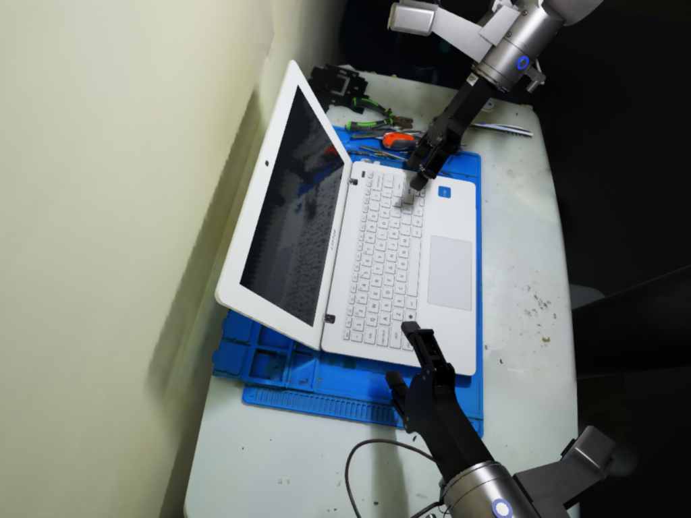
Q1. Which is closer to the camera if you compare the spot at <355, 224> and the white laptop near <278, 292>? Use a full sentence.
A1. Of the spot at <355, 224> and the white laptop near <278, 292>, nearest the camera position is the white laptop near <278, 292>.

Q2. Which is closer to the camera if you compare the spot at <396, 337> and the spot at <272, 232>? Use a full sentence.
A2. Of the spot at <396, 337> and the spot at <272, 232>, nearest the camera position is the spot at <272, 232>.

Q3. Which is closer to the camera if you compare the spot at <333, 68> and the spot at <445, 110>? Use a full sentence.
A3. Of the spot at <333, 68> and the spot at <445, 110>, nearest the camera position is the spot at <445, 110>.

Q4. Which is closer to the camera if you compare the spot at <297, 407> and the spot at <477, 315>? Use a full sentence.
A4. Of the spot at <297, 407> and the spot at <477, 315>, nearest the camera position is the spot at <297, 407>.

